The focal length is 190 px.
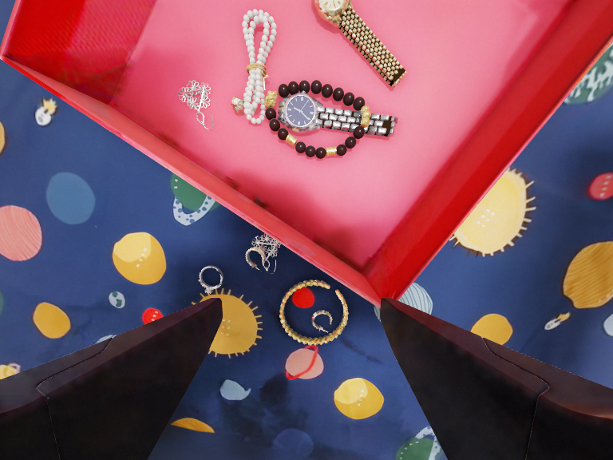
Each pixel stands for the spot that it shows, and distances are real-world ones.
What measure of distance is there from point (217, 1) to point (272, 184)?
0.126m

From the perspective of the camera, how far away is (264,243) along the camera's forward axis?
0.152 metres

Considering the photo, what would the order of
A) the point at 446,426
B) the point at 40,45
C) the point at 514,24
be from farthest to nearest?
the point at 514,24
the point at 40,45
the point at 446,426

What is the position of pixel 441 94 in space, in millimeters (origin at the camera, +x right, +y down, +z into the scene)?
(97, -97, 132)

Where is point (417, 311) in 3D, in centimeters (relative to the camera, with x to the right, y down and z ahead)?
(3.8, 2.8, 6.4)

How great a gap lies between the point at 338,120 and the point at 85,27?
15.8 centimetres

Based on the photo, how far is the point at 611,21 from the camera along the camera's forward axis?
0.290 feet

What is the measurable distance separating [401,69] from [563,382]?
0.539 ft

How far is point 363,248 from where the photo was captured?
152 mm

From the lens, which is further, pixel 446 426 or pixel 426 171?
pixel 426 171

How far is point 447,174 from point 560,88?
0.187 ft

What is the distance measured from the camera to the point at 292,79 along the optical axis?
0.133m

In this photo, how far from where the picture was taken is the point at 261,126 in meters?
0.139

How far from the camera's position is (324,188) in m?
0.145

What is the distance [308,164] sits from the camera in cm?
14.2

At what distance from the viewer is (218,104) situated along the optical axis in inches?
5.39

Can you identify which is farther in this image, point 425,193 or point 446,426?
point 425,193

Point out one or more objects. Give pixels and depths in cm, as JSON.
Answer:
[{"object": "gold bangle", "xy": [319, 339], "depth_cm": 16.4}, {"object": "gold wristwatch", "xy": [367, 48], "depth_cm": 12.3}, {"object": "dark bead bracelet", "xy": [343, 148], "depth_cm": 13.2}, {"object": "silver filigree earring", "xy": [204, 90], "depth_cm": 13.3}, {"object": "silver wristwatch", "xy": [303, 113], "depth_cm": 12.8}, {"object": "white pearl necklace", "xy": [236, 106], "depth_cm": 12.9}]
